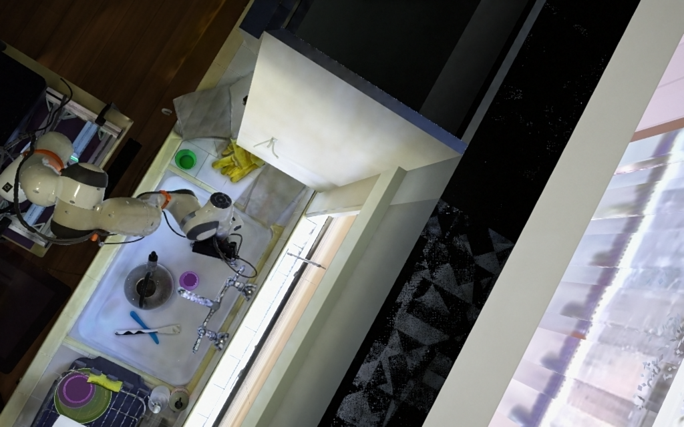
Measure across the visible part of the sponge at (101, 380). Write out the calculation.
Actual span ≈ 11.4 cm
Edge pixels: (88, 376), (120, 387)
Span in pixels = √((120 − 88)² + (387 − 376)²) = 34 px
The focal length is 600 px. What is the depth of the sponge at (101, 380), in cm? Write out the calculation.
Distance = focal length × actual span ÷ span in pixels = 600 × 11.4 ÷ 34 = 201.2 cm
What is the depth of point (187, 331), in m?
2.47
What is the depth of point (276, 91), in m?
1.11
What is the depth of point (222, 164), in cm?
230.8
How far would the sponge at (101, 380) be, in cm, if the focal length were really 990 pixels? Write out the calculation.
Distance = focal length × actual span ÷ span in pixels = 990 × 11.4 ÷ 34 = 331.9 cm
